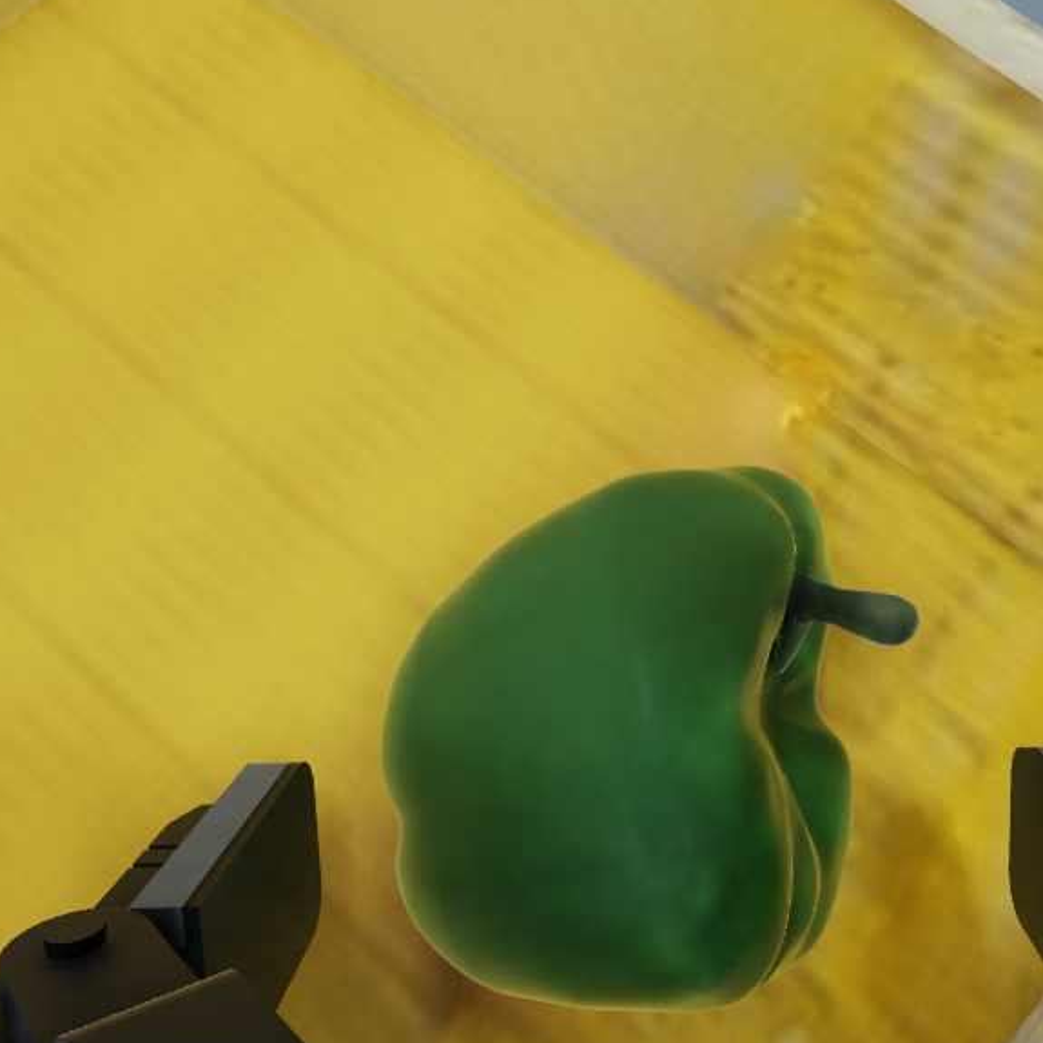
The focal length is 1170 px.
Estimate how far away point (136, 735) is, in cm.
19.6
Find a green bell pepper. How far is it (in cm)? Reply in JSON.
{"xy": [548, 793], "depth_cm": 13.3}
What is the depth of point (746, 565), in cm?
14.3
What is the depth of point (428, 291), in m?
0.223
